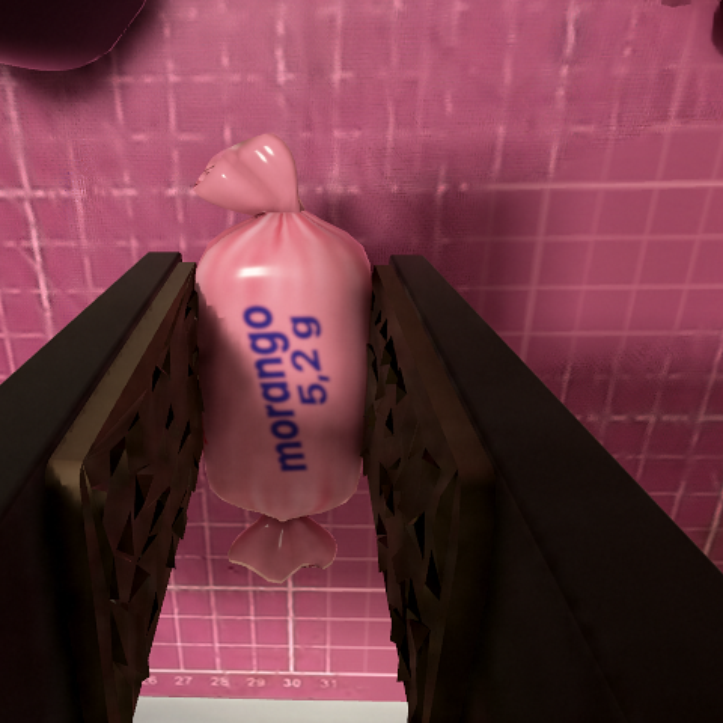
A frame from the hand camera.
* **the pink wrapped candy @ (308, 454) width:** 19 mm
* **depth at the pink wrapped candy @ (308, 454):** 77 mm
